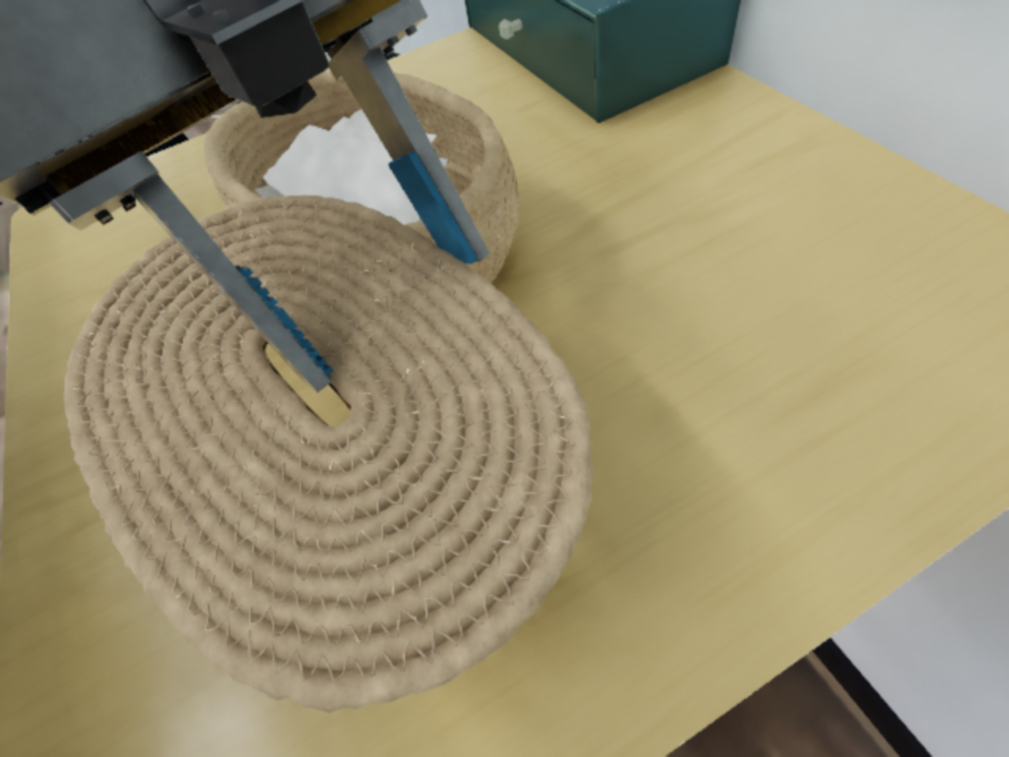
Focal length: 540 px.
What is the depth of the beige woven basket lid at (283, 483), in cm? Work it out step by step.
True size: about 15.1 cm
Opposite edges: (156, 600), (498, 290)
Size in the image = sqrt((498 - 156)^2 + (600 - 290)^2) = 462 px
Depth = focal length * true size / size in the image = 540 * 15.1 / 462 = 17.6 cm
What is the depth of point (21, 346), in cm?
39.8
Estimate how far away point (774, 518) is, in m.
0.258
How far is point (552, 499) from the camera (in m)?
0.166
